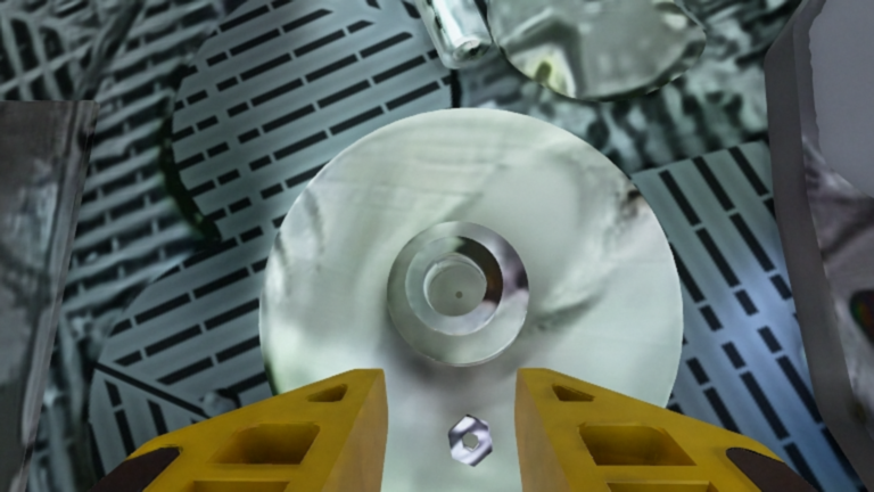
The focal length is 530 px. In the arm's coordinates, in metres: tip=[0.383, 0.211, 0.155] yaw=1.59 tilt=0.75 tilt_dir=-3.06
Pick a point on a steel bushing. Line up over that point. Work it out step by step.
Steel bushing: at (448, 30)
Where the gripper would land: (467, 380)
Gap right in the picture ≈ -0.007 m
Gap up in the picture ≈ 0.143 m
Picture right, in the arm's axes = (cos(yaw), sin(yaw)) = (cos(1.59), sin(1.59)) = (-0.019, 1.000)
Picture up, in the arm's axes = (-sin(yaw), cos(yaw)) = (-1.000, -0.019)
Move = gap right × picture right + gap up × picture up = -0.007 × (-0.019, 1.000) + 0.143 × (-1.000, -0.019) = (-0.143, -0.010) m
Goal = tip + move = (0.383, 0.211) + (-0.143, -0.010) = (0.240, 0.201) m
Distance to move = √((-0.143)² + (-0.010)²) = 0.143 m
Lined up already (within 0.02 m)? 0.143 ≥ 0.02, so no
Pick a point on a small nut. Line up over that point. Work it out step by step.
Small nut: at (456, 439)
Where the gripper would land: (467, 380)
Gap right in the picture ≈ -0.003 m
Gap up in the picture ≈ -0.017 m
Picture right, in the arm's axes = (cos(yaw), sin(yaw)) = (cos(1.59), sin(1.59)) = (-0.019, 1.000)
Picture up, in the arm's axes = (-sin(yaw), cos(yaw)) = (-1.000, -0.019)
Move = gap right × picture right + gap up × picture up = -0.003 × (-0.019, 1.000) + (-0.017) × (-1.000, -0.019) = (0.017, -0.003) m
Goal = tip + move = (0.383, 0.211) + (0.017, -0.003) = (0.400, 0.208) m
Distance to move = √(0.017² + (-0.003)²) = 0.017 m
Lined up already (within 0.02 m)? 0.017 < 0.02, so yes
